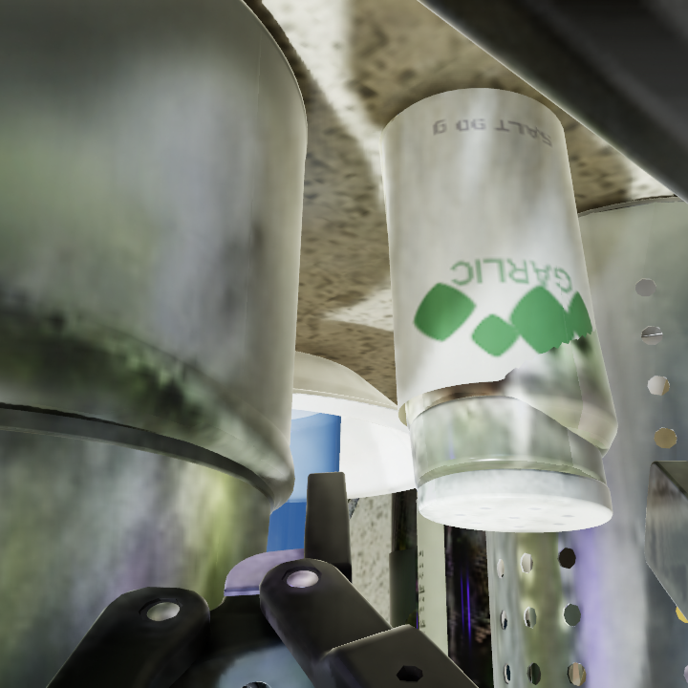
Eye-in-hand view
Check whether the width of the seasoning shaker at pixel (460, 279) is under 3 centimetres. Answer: no
